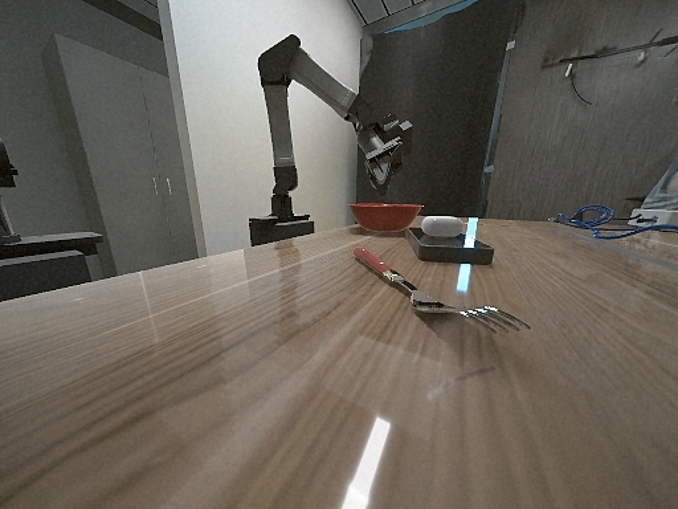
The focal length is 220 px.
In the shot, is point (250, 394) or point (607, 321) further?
point (607, 321)

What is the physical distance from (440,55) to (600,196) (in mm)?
1510

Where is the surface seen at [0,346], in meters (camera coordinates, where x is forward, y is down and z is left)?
(0.104, 0.044, 0.162)

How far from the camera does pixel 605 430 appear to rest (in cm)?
6.8

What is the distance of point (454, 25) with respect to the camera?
1.589m

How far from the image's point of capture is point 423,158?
6.125ft

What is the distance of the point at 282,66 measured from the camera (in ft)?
1.755

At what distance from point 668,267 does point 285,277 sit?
1.350 feet

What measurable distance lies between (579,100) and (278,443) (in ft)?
7.599

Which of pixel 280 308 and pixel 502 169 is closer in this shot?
pixel 280 308

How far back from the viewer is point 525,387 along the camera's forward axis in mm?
84

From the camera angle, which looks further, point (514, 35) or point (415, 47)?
point (415, 47)

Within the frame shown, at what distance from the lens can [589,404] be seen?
3.02 inches

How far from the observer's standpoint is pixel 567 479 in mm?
56

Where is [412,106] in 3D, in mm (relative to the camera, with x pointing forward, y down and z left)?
(1842, -1260, -627)

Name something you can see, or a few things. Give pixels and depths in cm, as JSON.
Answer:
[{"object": "fork", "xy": [425, 306], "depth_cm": 14.0}, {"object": "blue cable", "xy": [595, 223], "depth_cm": 52.1}, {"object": "black phone", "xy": [472, 247], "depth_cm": 23.6}, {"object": "red bowl", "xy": [367, 212], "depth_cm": 42.6}]

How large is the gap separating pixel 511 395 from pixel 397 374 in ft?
0.134

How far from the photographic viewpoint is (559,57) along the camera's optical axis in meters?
1.402
